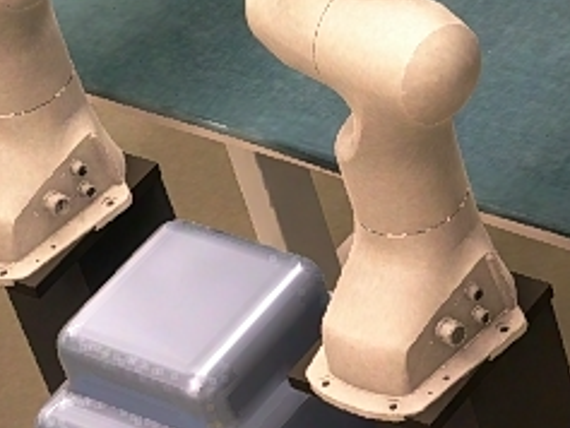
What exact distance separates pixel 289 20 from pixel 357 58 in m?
0.093

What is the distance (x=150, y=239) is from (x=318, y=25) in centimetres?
47.7

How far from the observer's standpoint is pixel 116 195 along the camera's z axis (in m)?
3.325

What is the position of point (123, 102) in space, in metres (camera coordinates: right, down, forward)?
(-0.174, -0.121, 3.494)

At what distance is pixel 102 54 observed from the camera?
3.553 m

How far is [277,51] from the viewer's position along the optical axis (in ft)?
9.506

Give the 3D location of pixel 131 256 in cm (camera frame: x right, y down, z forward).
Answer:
(-16.0, 4.4, 338.3)

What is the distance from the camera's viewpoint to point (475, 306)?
3.005 metres

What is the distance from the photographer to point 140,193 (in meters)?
3.346

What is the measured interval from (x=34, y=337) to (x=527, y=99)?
1.981 feet

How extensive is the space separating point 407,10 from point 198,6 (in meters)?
0.809

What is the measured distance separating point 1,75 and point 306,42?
1.560 ft

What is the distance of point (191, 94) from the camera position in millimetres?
3454

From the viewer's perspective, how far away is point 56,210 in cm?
328.3

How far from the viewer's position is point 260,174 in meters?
4.027

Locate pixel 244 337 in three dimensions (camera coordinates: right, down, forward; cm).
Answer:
(-3.9, 11.8, 309.9)

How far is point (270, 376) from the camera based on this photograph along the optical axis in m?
3.127
